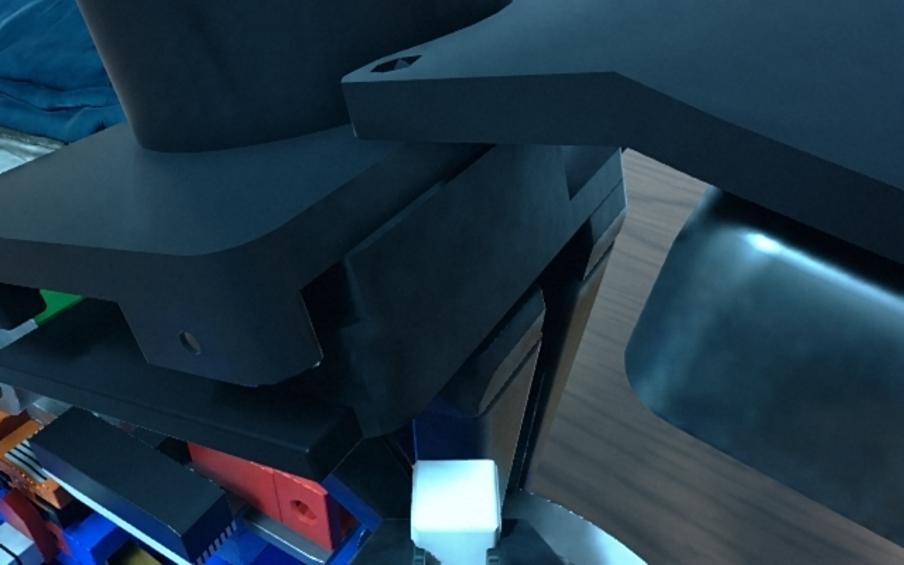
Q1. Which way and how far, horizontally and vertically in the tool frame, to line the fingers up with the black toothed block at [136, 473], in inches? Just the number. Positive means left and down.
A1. [+3.1, +2.0]

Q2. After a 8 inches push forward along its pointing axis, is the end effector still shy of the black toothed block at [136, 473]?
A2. no

